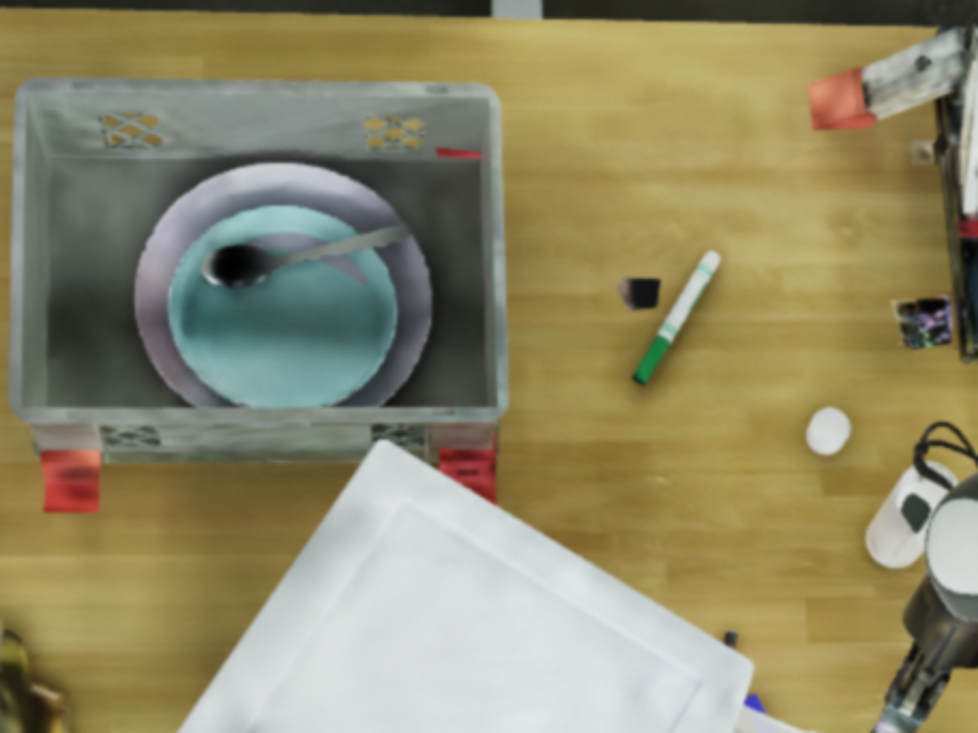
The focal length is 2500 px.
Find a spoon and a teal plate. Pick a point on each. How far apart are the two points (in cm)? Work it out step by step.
Spoon: at (241, 264), depth: about 212.3 cm
Teal plate: at (312, 303), depth: about 212.4 cm
Gap across the image: about 6.8 cm
Depth gap = 212.4 - 212.3 = 0.1 cm
Total distance = sqrt(gap across the image^2 + depth gap^2) = sqrt(6.8^2 + 0.1^2) = 6.8 cm
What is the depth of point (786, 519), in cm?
212.6
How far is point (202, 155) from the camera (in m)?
2.148
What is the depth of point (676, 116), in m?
2.206
